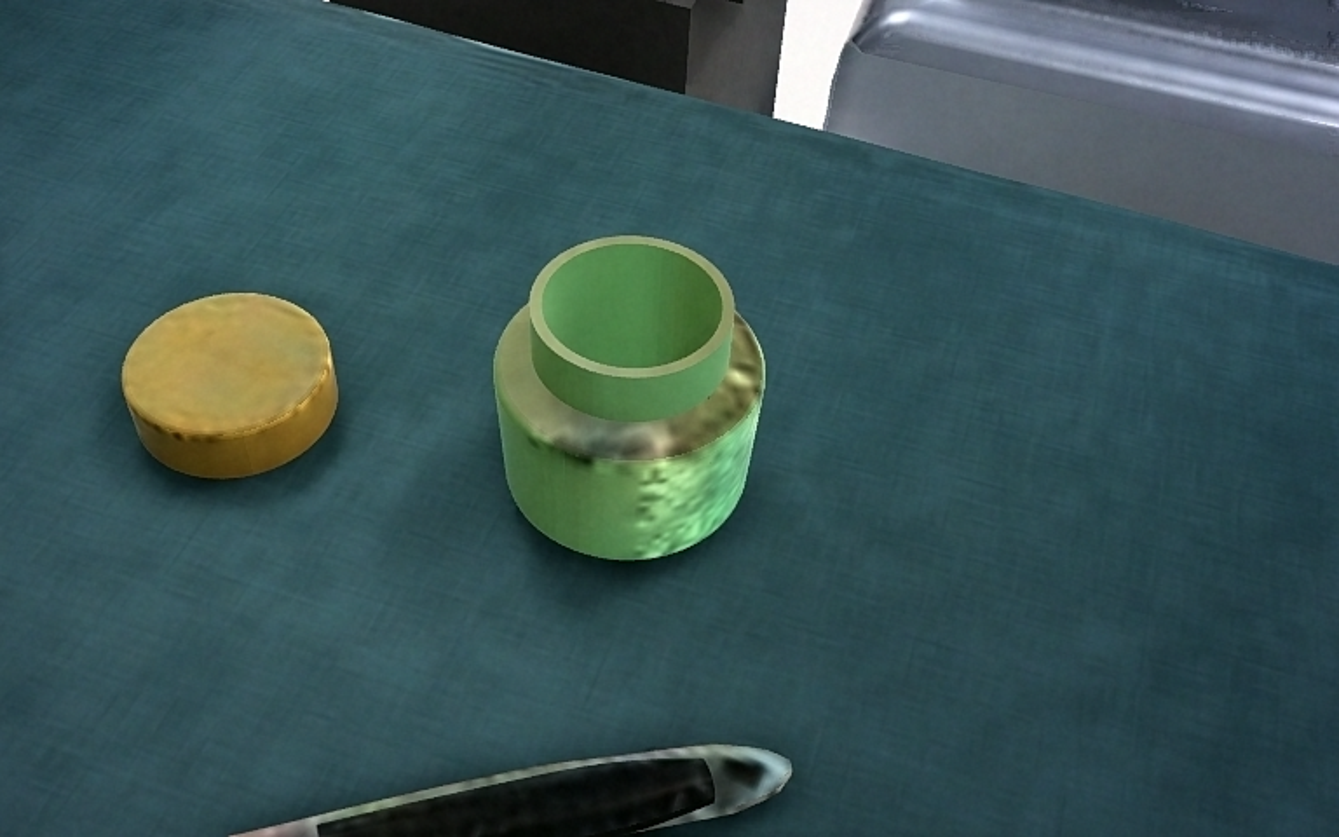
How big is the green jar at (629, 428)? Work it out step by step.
True span ≈ 7.0 cm
Endpoints: (629, 235), (629, 559)
Span in pixels = 559 - 235 = 324 px
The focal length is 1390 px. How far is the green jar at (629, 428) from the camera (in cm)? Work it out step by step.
Depth = focal length × true span / span in pixels = 1390 × 7.0 / 324 = 30.0 cm
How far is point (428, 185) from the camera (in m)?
0.391
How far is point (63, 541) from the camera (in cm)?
30.4
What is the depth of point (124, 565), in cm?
30.0
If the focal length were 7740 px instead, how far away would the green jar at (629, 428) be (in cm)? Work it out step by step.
Depth = focal length × true span / span in pixels = 7740 × 7.0 / 324 = 167.2 cm
